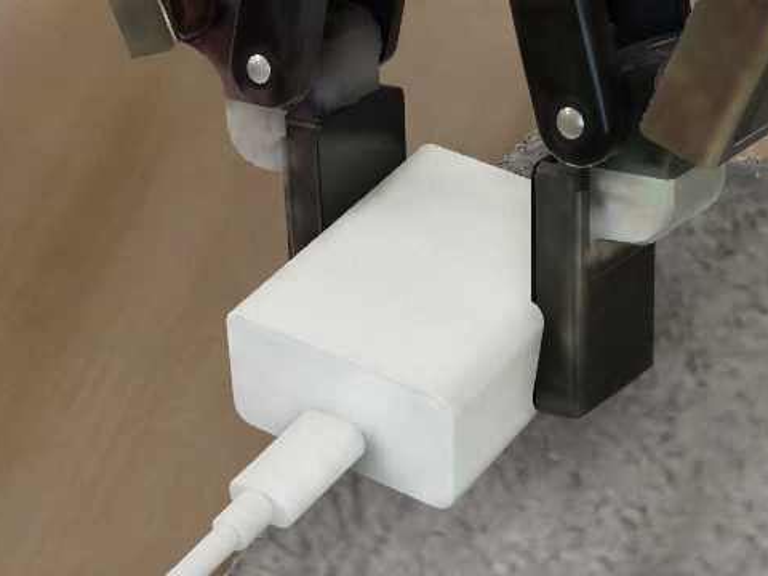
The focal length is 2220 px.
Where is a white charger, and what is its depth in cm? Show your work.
Pixel: (420, 328)
Opposite edges: (229, 343), (535, 415)
Apparent size = sqrt((535 - 229)**2 + (415 - 343)**2) = 314 px
Physical size ~ 4.3 cm
Depth = focal length * physical size / apparent size = 2220 * 4.3 / 314 = 30.4 cm
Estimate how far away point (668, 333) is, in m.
0.350
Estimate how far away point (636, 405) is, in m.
0.343
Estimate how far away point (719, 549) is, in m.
0.309
